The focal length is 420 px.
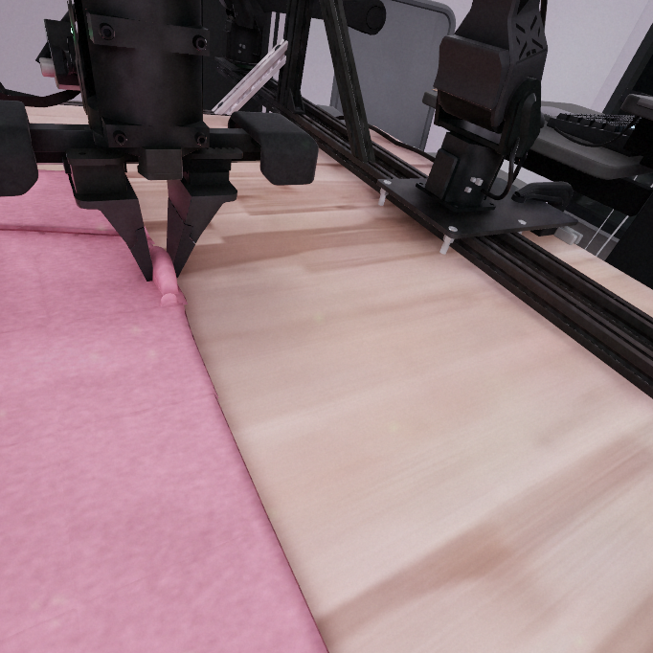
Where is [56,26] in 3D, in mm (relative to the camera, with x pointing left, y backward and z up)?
(145, -228, 161)

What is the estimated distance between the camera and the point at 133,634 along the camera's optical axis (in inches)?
5.33

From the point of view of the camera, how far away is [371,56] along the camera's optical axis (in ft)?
4.803

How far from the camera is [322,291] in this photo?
32.2 cm

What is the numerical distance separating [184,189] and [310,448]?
6.32 inches

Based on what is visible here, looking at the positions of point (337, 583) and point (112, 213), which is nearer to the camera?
point (337, 583)

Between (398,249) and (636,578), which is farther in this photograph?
(398,249)

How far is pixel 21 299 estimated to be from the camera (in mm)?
243

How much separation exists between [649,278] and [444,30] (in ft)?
4.336

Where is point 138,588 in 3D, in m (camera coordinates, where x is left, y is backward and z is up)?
(0.066, -0.146, -0.092)

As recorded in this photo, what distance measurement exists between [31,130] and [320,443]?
205 mm

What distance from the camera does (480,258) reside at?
0.409m

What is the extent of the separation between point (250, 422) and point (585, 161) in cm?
60.5

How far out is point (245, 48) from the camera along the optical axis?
0.793 m

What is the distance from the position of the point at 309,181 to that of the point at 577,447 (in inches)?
8.88

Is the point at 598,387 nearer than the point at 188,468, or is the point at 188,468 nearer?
the point at 188,468

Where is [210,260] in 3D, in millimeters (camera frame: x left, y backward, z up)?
(89, -323, 50)

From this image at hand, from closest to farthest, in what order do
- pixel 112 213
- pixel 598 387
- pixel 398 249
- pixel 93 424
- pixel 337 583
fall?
pixel 337 583 < pixel 93 424 < pixel 112 213 < pixel 598 387 < pixel 398 249

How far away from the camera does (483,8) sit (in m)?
0.335

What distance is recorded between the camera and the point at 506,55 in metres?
0.331

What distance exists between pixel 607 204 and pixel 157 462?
707 mm

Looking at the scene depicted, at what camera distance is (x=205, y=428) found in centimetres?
20.1

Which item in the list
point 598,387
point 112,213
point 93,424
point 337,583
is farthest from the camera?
point 598,387
